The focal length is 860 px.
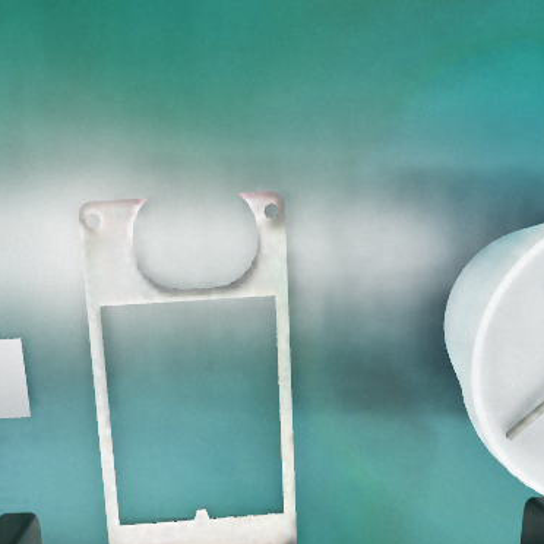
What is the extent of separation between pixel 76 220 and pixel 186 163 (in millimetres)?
30

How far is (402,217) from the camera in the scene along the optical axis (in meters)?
0.22

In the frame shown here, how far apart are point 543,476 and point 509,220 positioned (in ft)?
0.22

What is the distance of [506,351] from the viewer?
18.4 cm

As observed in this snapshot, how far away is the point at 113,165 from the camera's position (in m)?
0.21

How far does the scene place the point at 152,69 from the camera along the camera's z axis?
0.21m

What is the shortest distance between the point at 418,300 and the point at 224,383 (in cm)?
5.4

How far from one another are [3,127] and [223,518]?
112mm

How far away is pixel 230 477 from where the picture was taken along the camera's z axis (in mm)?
221

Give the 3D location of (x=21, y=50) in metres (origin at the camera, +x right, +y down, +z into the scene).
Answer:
(-0.058, -0.051, 0.202)

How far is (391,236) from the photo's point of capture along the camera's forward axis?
0.712 feet

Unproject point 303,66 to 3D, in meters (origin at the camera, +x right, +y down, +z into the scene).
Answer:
(0.007, -0.048, 0.209)

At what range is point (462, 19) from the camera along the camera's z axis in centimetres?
21.2

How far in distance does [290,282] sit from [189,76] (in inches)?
2.16

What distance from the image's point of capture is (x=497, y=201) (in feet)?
0.72

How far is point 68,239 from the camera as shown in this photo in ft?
0.68

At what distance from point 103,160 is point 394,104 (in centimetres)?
7.1

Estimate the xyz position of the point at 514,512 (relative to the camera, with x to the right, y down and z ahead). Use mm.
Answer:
(66, 65, 231)
